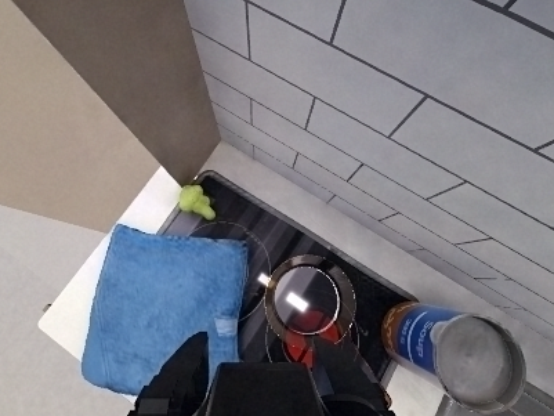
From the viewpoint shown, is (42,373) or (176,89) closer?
(176,89)

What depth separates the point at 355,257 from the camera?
289 mm

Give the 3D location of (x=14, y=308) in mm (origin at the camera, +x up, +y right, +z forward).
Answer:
(-358, -933, 837)

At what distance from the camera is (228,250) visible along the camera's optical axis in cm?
26.0

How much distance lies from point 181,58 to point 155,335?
24.0 centimetres

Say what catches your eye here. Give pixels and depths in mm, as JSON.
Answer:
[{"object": "green broccoli", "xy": [195, 196], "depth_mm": 267}]

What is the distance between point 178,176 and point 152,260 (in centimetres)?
9.1

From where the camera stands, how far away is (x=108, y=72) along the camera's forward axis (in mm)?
134

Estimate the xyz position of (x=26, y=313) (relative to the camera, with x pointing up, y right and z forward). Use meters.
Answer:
(-0.371, -0.886, 0.837)

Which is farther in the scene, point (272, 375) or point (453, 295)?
point (453, 295)

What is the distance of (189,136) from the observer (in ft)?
0.79

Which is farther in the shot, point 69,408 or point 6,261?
point 6,261

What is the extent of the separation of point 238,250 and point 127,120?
0.15 metres

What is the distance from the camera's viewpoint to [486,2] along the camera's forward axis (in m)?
0.09

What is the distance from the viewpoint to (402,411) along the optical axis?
255 mm

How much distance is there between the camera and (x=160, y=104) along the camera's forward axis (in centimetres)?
18.2

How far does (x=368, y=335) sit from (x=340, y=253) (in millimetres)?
84

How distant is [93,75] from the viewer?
127 millimetres
